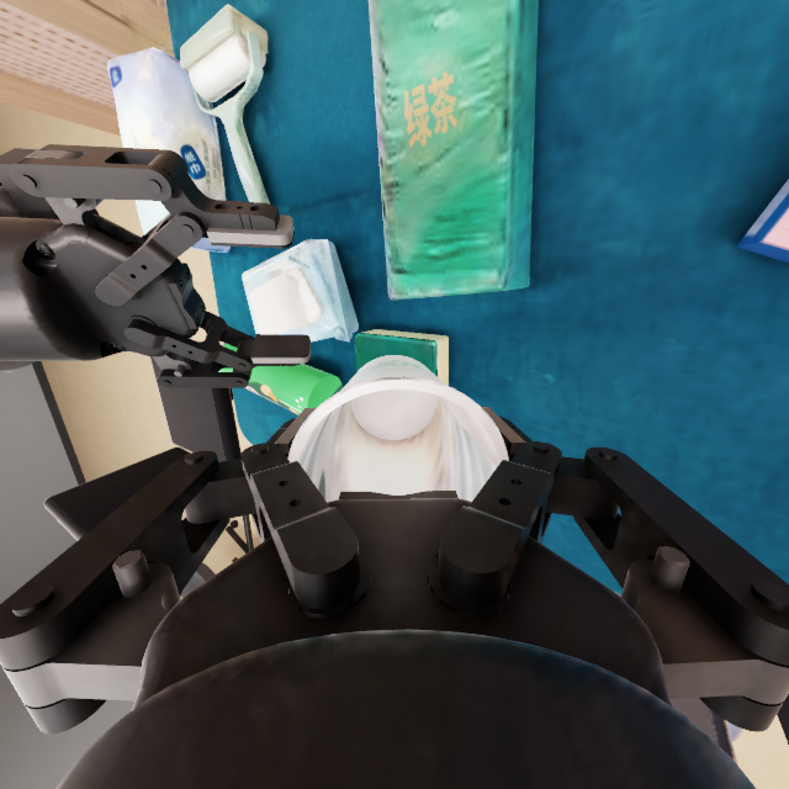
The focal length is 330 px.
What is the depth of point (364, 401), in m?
0.19
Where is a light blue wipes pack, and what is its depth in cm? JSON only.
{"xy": [279, 295], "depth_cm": 41.2}
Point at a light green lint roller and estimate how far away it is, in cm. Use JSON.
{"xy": [226, 68], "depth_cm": 37.4}
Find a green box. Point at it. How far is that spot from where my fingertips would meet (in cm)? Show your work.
Where the fingertips would meet: at (397, 425), depth: about 15.3 cm
Green box: at (480, 75), depth: about 20.5 cm
Ahead = object depth - fingertip depth = 20.5 - 15.3 = 5.2 cm
Right of the fingertips: about 5.2 cm
Down from the fingertips: about -21.2 cm
Total distance = sqrt(ahead^2 + right^2 + down^2) = sqrt(5.2^2 + 5.2^2 + (-21.2)^2) = 22.4 cm
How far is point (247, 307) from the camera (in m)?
0.53
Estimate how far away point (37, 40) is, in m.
0.57
